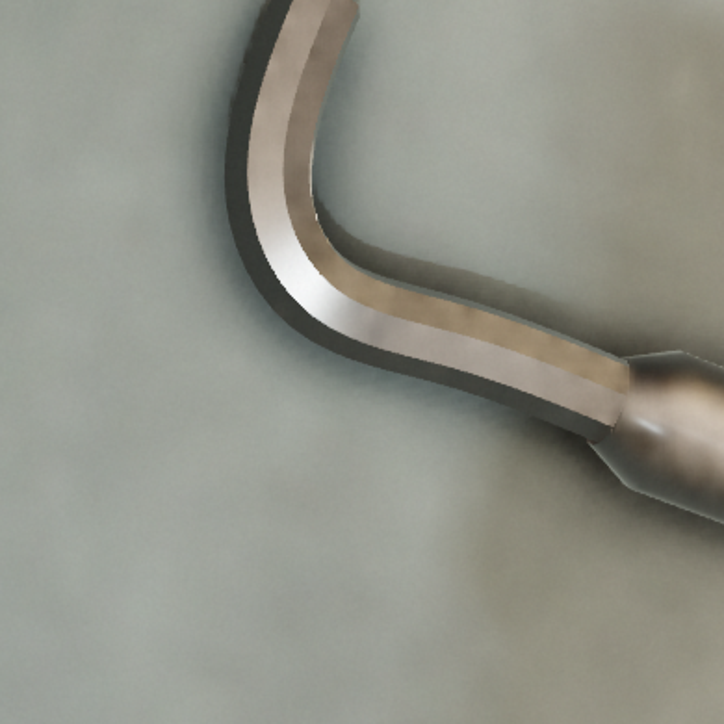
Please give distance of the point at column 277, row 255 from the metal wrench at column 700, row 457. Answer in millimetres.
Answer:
51
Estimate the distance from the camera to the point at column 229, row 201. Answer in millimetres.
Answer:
380
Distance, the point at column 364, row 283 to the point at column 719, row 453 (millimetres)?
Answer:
43
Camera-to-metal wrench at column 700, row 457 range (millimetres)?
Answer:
389
